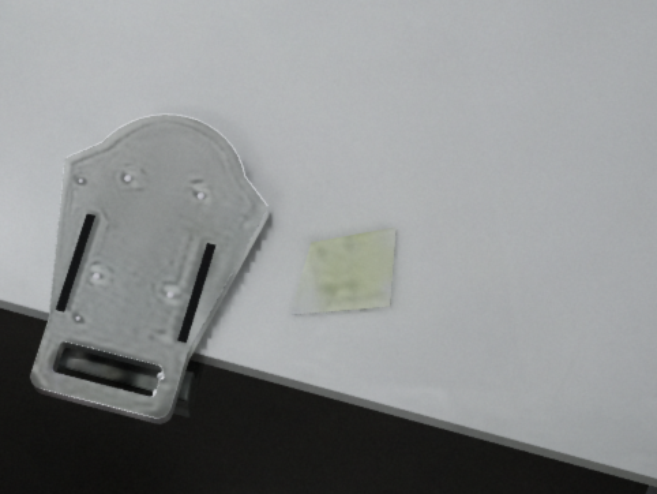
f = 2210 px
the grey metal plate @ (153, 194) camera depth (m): 2.00
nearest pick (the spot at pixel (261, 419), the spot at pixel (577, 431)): spot at pixel (577, 431)
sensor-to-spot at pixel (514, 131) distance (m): 2.03
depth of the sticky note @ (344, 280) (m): 1.99
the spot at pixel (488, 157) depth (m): 2.03
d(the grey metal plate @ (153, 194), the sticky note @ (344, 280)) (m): 0.19
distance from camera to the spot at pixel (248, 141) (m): 2.04
